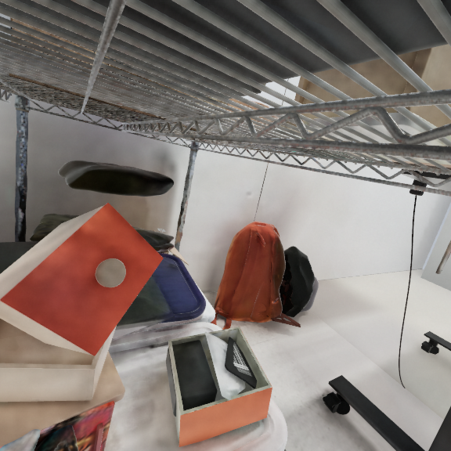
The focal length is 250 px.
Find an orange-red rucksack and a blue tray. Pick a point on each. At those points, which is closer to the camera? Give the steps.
Orange-red rucksack: pixel (250, 260), depth ≈ 105.4 cm
Blue tray: pixel (176, 294), depth ≈ 55.8 cm
Comparison: 55.8 < 105.4
Closer: blue tray
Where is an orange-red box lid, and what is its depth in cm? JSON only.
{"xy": [64, 299], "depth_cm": 21.3}
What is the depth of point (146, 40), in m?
0.137
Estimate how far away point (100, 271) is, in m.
0.221
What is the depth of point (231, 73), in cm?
13.9
